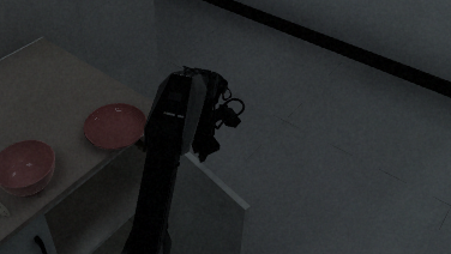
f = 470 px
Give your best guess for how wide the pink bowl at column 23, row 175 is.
Somewhere near 0.15 m.
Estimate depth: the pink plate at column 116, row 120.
That's 1.31 m.
